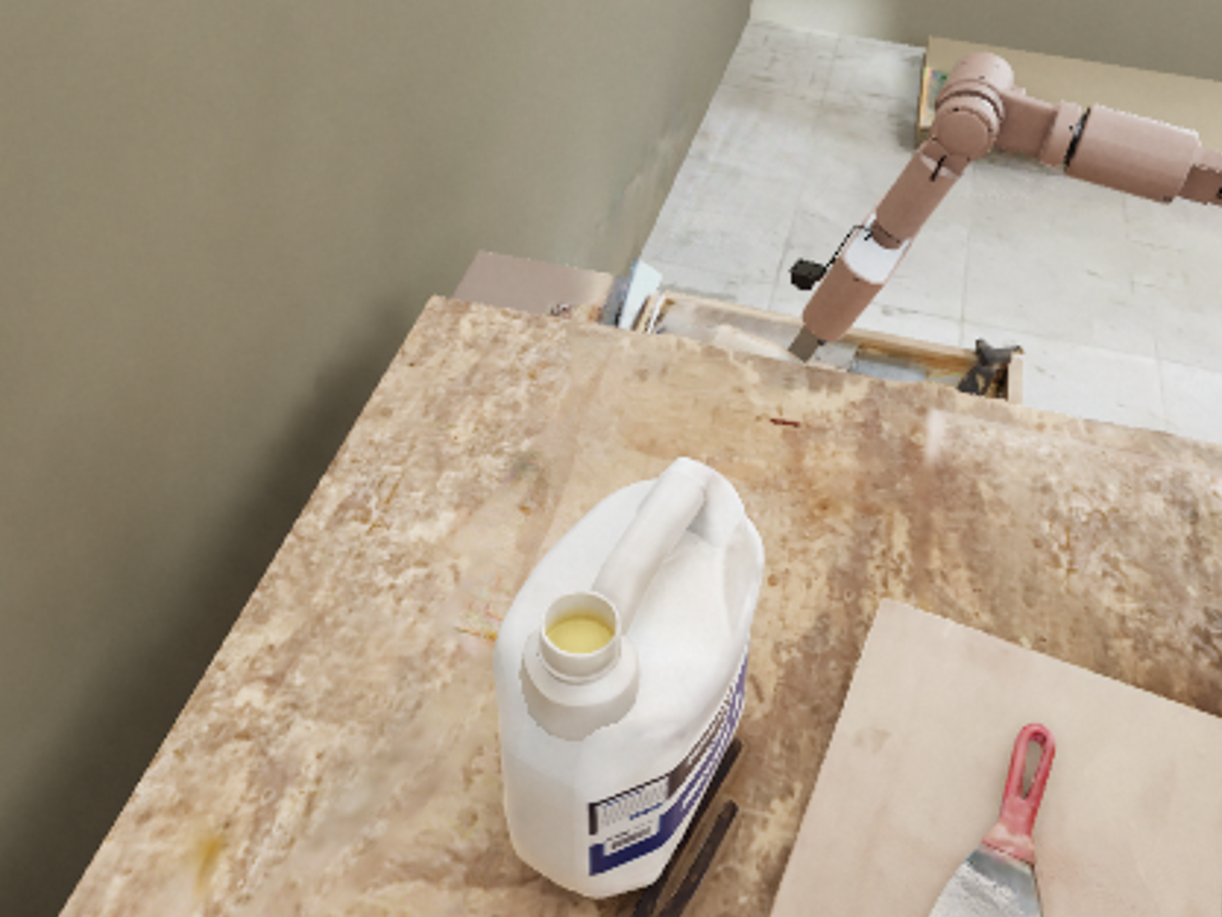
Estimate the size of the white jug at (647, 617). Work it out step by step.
True size ≈ 27.8 cm
Opposite edges: (526, 860), (719, 474)
Size in the image = √((719 − 526)² + (860 − 474)²) = 432 px
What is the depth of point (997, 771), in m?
0.847
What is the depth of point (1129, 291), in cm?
281.1
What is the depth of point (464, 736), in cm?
84.7
